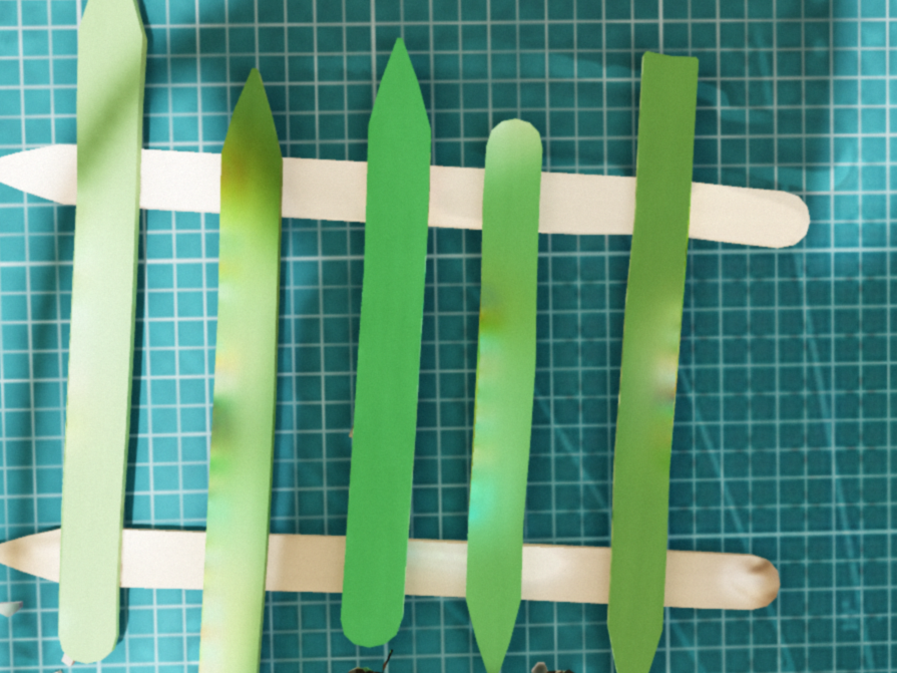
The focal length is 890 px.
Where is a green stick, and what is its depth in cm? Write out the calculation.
Pixel: (391, 331)
Edge pixels: (371, 646), (405, 47)
Span in the image = √((405 - 371)² + (646 - 47)²) = 600 px
Actual span ≈ 10.1 cm
Depth = focal length · actual span / span in the image = 890 · 10.1 / 600 = 15.0 cm
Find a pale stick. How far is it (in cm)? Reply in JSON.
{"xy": [748, 221], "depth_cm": 15.3}
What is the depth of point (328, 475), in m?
0.154
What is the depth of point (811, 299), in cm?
15.6
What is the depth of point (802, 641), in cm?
15.8
